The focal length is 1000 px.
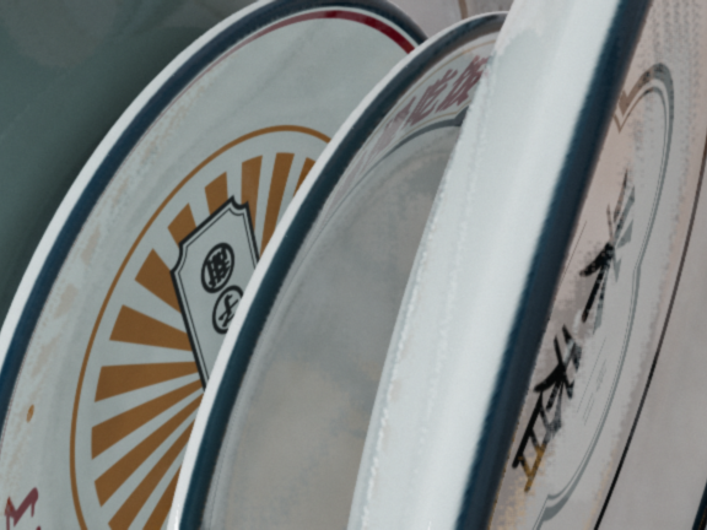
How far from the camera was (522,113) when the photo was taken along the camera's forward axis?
0.197 feet

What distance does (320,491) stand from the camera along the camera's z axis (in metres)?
0.220

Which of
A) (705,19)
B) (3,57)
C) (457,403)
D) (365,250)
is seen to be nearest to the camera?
(457,403)

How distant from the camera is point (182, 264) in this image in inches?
9.02

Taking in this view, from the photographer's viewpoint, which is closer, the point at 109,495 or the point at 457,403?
the point at 457,403

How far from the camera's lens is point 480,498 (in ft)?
0.182

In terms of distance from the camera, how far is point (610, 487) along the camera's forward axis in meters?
0.204

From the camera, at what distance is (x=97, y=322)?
208 millimetres

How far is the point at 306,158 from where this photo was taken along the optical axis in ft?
0.856

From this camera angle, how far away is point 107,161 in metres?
0.174

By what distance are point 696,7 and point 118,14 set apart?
115mm

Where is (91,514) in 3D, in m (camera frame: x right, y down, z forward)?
(-0.058, 0.055, 0.223)

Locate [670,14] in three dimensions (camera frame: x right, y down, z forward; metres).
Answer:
(0.048, -0.038, 0.149)

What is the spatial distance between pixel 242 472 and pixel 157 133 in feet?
0.219

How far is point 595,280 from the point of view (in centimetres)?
15.5

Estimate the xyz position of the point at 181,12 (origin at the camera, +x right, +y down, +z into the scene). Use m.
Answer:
(-0.038, -0.056, 0.223)

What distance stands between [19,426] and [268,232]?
0.295ft

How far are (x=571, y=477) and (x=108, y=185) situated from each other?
0.098 m

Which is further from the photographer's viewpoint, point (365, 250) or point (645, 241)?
point (365, 250)

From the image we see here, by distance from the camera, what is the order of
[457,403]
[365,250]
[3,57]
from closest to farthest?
[457,403], [3,57], [365,250]

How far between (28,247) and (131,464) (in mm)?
61

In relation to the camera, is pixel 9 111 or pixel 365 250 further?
pixel 365 250

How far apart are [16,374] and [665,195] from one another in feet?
0.394
